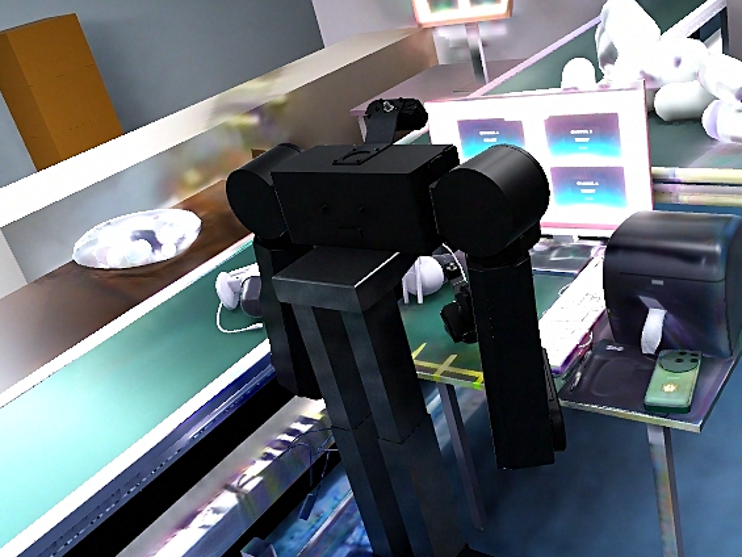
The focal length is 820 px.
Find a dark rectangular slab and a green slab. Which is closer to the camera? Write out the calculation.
Dark rectangular slab: pixel (565, 256), depth ≈ 191.0 cm
Green slab: pixel (671, 377), depth ≈ 139.7 cm
Depths: 139.7 < 191.0
Answer: green slab
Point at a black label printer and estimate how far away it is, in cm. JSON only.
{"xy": [679, 254], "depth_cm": 142.2}
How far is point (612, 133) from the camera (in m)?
1.69
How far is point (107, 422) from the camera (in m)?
1.49
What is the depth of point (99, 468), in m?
1.37
